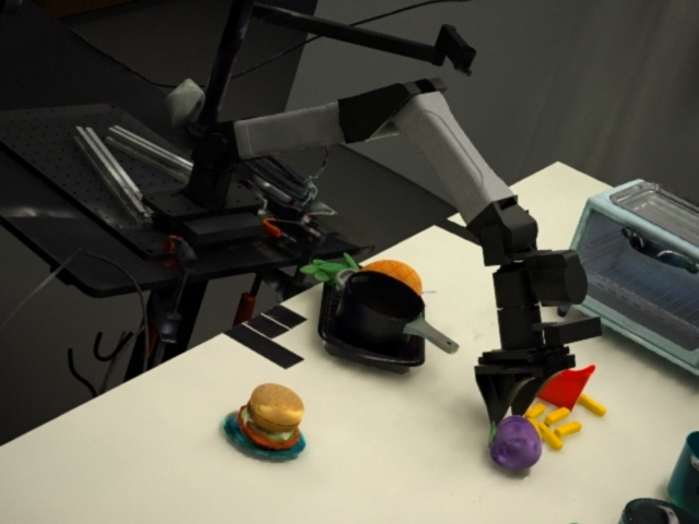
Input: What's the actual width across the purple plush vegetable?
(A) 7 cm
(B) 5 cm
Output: (A) 7 cm
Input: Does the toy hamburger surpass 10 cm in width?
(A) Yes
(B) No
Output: (B) No
